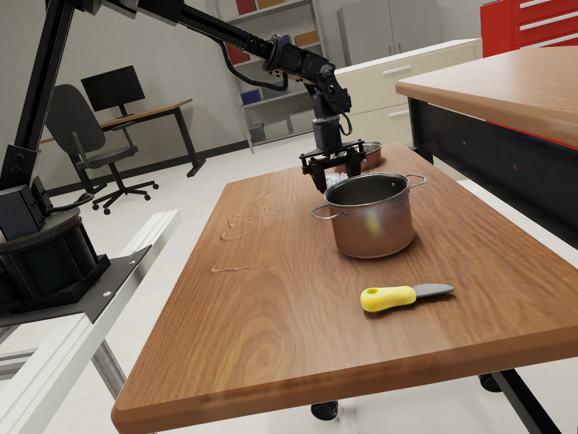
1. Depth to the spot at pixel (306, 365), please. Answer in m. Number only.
0.289
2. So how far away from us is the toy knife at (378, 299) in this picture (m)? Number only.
0.315
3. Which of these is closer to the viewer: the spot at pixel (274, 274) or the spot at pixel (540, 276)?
spot at pixel (540, 276)
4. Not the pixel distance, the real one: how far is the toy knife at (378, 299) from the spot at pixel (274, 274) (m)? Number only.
0.145
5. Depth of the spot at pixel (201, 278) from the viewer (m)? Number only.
0.461
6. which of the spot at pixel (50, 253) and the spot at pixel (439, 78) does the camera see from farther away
spot at pixel (439, 78)
